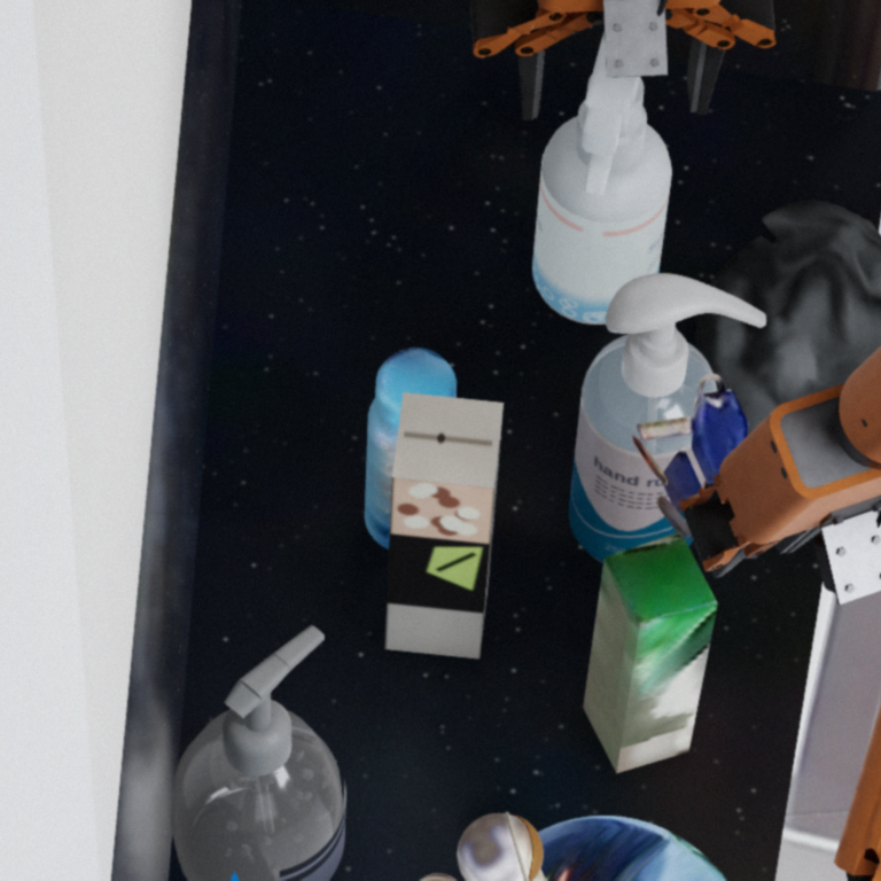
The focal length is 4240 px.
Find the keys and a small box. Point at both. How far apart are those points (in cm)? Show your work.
Keys: pixel (716, 434), depth ≈ 186.9 cm
Small box: pixel (450, 467), depth ≈ 193.8 cm
Gap across the image ≈ 12.1 cm
Depth gap = 193.8 - 186.9 = 6.9 cm
Total distance = sqrt(gap across the image^2 + depth gap^2) = sqrt(12.1^2 + 6.9^2) = 13.9 cm
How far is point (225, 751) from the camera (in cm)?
191.2
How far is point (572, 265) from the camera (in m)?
2.136
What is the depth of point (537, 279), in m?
2.176
